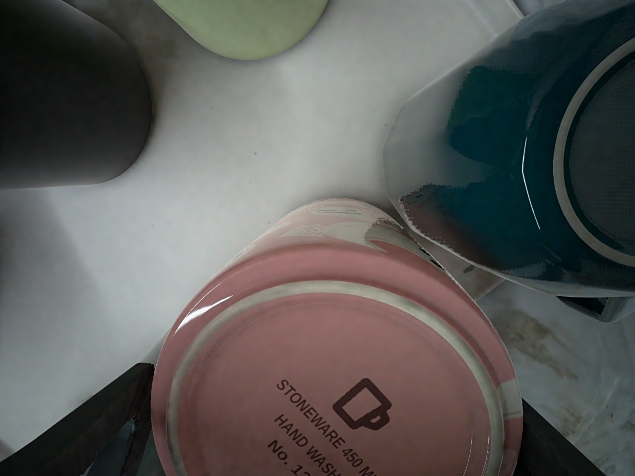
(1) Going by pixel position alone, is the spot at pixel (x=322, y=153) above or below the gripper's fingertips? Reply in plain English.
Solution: The spot at pixel (x=322, y=153) appears above the gripper's fingertips in the camera image.
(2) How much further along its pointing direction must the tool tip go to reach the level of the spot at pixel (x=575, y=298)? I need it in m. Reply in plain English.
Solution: To be level with the spot at pixel (x=575, y=298), the gripper must still advance 0.061 metres.
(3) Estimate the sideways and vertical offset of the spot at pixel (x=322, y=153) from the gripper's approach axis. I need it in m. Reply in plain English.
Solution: Aligning the claw with the spot at pixel (x=322, y=153) in the gripper's own frame takes 0.004 metres left and 0.030 metres up.
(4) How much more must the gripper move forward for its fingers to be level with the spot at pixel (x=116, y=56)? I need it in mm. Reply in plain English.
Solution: Moving straight along its axis, the tool tip reaches the level of the spot at pixel (x=116, y=56) after 104 millimetres.
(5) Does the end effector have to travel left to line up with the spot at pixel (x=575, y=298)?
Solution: No
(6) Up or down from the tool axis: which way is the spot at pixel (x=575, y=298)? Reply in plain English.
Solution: In the tool frame, pointing straight at the spot at pixel (x=575, y=298) requires the gripper to move down.
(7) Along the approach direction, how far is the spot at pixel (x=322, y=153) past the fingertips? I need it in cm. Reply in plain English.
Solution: The spot at pixel (x=322, y=153) lies ahead of the gripper tips, along the gripper axis, by 11.3 centimetres.
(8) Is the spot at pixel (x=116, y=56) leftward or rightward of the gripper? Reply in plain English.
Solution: In this image, the spot at pixel (x=116, y=56) sits on the gripper's left.
